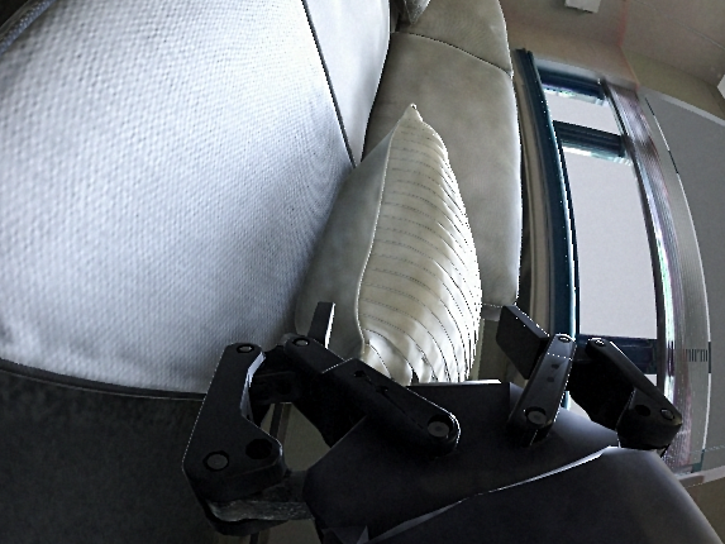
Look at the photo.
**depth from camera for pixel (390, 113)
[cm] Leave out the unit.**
74.3

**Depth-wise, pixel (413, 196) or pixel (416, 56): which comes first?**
pixel (413, 196)

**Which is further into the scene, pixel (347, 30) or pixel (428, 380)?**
pixel (347, 30)

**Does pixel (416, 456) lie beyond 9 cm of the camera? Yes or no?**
No

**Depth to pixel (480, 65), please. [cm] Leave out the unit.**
89.7

